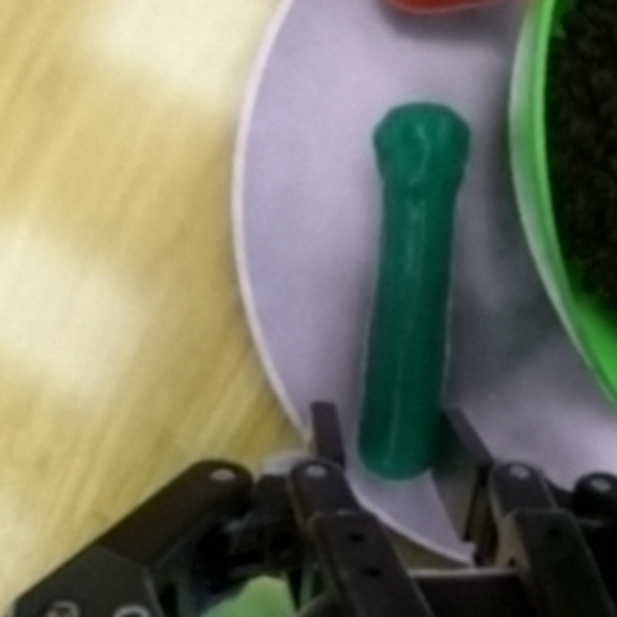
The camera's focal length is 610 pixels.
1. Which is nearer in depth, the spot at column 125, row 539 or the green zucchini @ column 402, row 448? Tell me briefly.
The spot at column 125, row 539.
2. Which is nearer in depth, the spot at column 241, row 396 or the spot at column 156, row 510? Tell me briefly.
The spot at column 156, row 510.
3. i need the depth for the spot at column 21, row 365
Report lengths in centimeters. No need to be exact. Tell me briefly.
Around 18cm.
